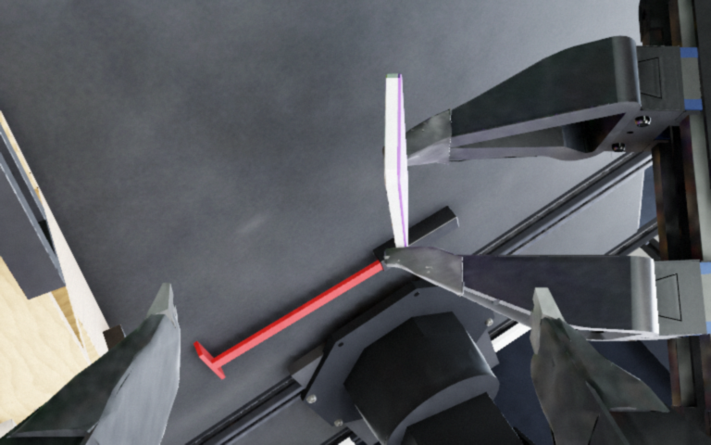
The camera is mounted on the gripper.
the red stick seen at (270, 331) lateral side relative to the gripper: left
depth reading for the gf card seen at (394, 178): 14.3 cm
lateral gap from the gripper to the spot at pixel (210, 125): 8.5 cm to the left
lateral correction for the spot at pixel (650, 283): right
